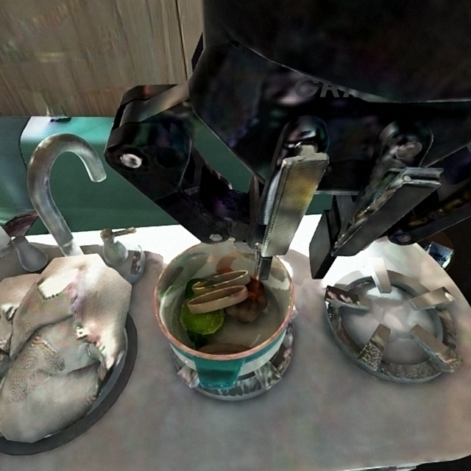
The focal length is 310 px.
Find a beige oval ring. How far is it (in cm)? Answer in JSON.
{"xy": [221, 294], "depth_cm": 29.7}
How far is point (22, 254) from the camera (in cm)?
36.0
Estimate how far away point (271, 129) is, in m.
0.080
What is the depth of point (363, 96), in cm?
4.7
